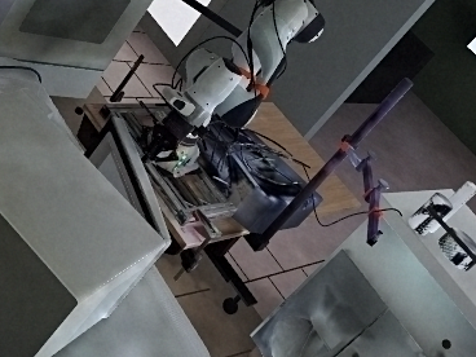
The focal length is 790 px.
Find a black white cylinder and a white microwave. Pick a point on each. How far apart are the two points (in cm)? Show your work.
Black white cylinder: at (419, 223), depth ≈ 289.0 cm
White microwave: at (10, 270), depth ≈ 157.2 cm
Gap across the image ≈ 123.1 cm
Depth gap = 289.0 - 157.2 = 131.8 cm
Straight-line distance = √(gap across the image² + depth gap²) = √(123.1² + 131.8²) = 180.3 cm
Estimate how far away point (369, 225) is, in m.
2.023
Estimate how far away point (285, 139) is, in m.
3.335
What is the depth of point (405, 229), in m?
2.912
